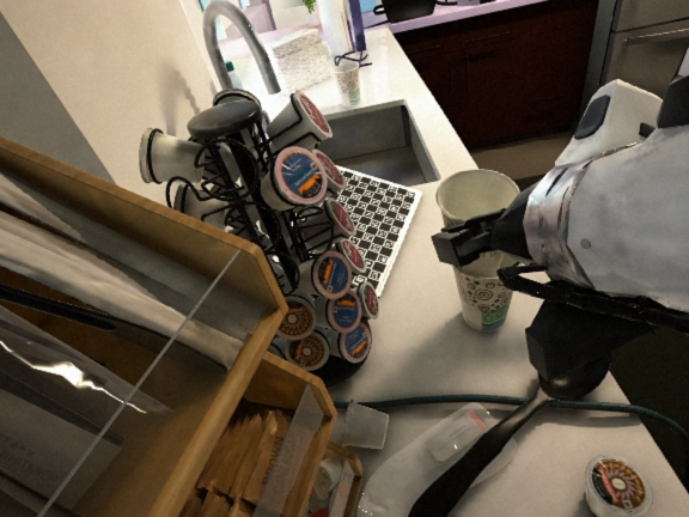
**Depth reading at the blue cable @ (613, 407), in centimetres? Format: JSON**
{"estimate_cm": 39.7}

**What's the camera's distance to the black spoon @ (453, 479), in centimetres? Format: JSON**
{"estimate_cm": 37.3}

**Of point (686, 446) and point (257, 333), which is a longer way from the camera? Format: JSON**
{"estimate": "point (686, 446)"}

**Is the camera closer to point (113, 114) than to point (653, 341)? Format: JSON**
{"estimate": true}

